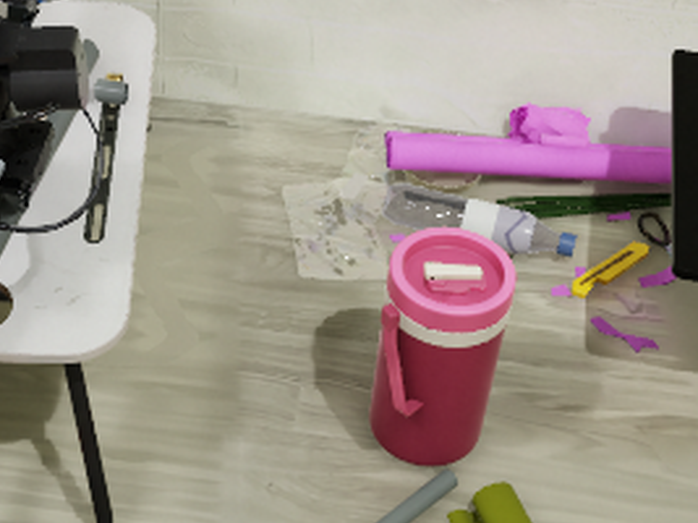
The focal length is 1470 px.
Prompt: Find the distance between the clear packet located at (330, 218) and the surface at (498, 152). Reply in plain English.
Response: The distance is about 25 cm.

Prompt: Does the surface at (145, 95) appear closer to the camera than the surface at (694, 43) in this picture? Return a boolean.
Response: true

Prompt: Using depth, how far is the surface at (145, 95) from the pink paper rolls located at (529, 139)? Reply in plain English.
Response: About 57 cm.

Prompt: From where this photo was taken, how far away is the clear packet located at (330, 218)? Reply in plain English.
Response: 192 cm.

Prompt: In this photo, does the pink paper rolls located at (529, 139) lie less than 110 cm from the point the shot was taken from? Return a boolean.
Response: false

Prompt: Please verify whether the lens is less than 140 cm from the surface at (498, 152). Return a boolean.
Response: false

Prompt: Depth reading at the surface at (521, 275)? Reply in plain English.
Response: 189 cm.

